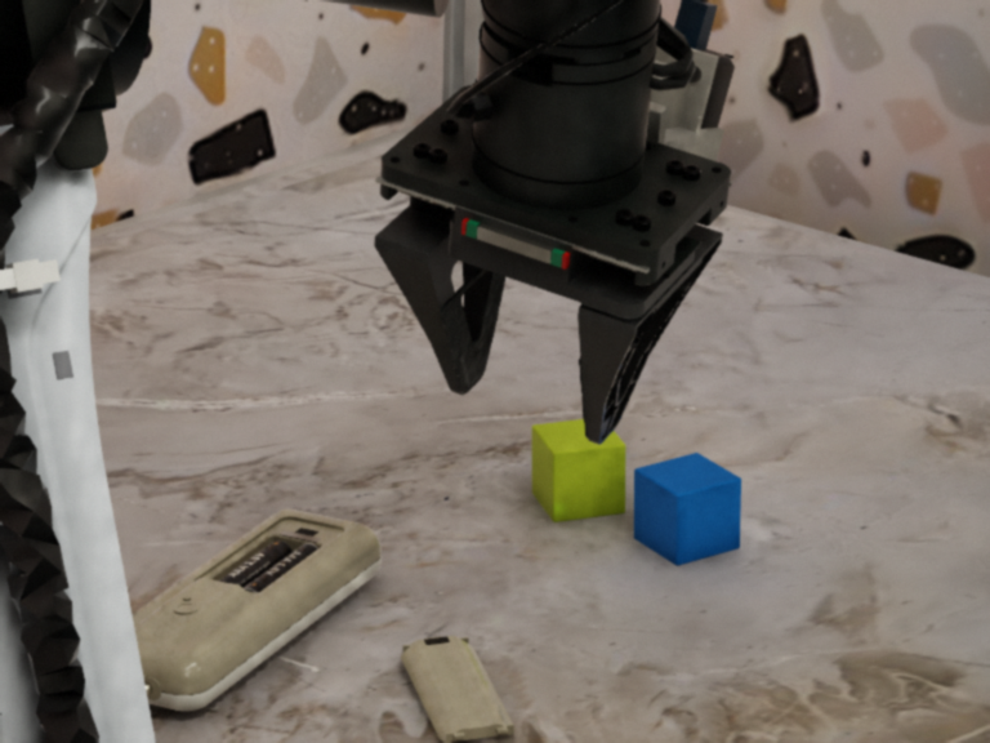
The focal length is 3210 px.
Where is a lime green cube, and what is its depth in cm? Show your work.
Position in the image: (580, 465)
Endpoints: (578, 419), (580, 518)
Size in pixels = √((580 - 578)² + (518 - 419)²) = 99 px
Actual size ≈ 4.1 cm
Depth = focal length · actual size / size in pixels = 3210 · 4.1 / 99 = 132.9 cm
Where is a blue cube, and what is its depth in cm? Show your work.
Position in the image: (679, 523)
Endpoints: (634, 509), (741, 509)
Size in pixels = 741 - 634 = 107 px
Actual size ≈ 4.1 cm
Depth = focal length · actual size / size in pixels = 3210 · 4.1 / 107 = 123.0 cm
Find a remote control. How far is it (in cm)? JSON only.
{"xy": [226, 628], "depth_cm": 110.7}
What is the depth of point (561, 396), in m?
1.358
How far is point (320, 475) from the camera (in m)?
1.284
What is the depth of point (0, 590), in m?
0.599
